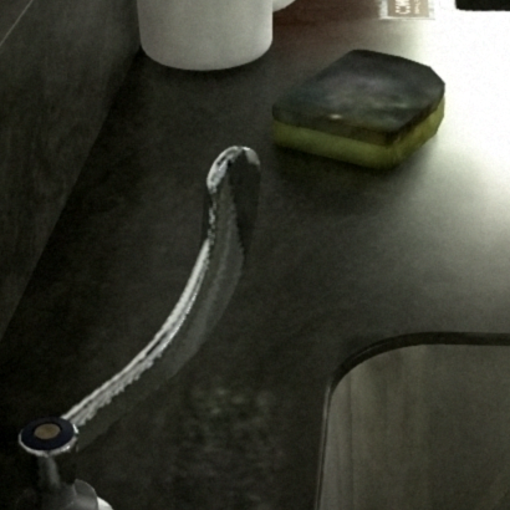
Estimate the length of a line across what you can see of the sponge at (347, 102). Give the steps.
Real size: about 7.5 cm
Endpoints: (292, 89), (440, 125)
Size in pixels = sqrt((440 - 292)^2 + (125 - 89)^2) = 152 px
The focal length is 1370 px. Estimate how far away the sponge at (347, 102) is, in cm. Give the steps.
Depth = focal length * real size / size in pixels = 1370 * 7.5 / 152 = 67.6 cm
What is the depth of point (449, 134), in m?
0.68
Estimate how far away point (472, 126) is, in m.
0.69
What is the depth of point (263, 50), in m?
0.76
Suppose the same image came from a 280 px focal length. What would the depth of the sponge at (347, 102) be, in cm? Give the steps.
Depth = focal length * real size / size in pixels = 280 * 7.5 / 152 = 13.8 cm
